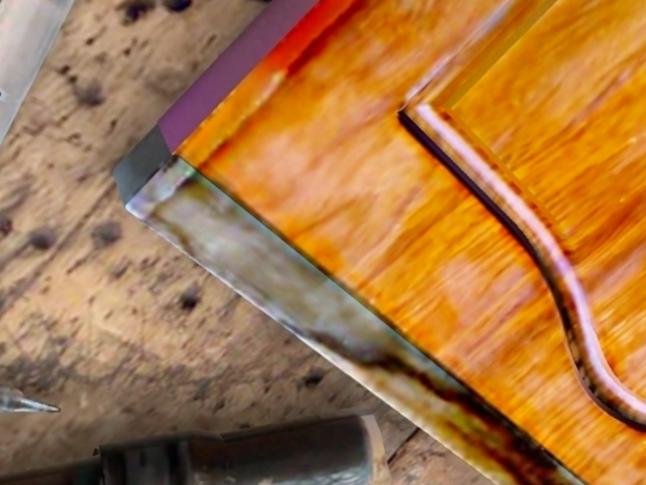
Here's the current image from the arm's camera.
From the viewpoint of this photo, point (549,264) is 401 millimeters away.
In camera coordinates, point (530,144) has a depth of 368 millimeters.
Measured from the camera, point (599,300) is 412 millimeters away.
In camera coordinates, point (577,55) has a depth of 357 millimeters.
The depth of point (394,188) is 360 millimeters.
